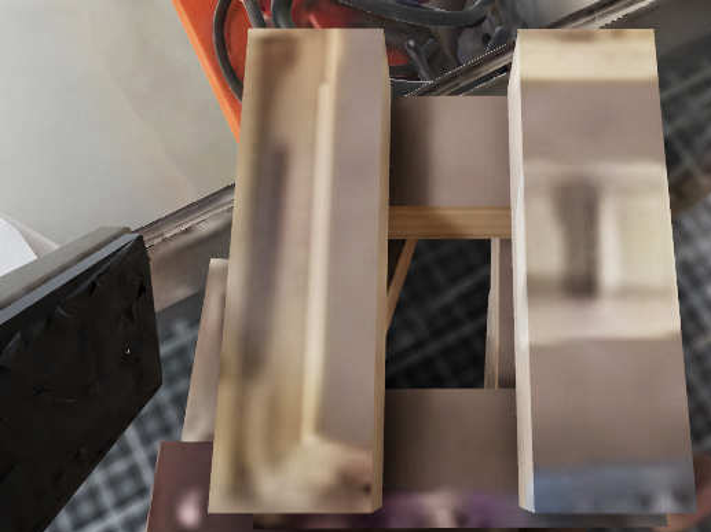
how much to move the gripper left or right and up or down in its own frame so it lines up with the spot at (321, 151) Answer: 1.8 centimetres to the left, 2.0 centimetres up
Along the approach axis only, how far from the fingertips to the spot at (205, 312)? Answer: 4.6 centimetres
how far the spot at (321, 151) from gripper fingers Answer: 2.9 centimetres
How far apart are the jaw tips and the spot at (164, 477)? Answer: 6.1 centimetres
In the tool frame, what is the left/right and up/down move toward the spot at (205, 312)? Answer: 5.0 centimetres to the left, 1.8 centimetres down
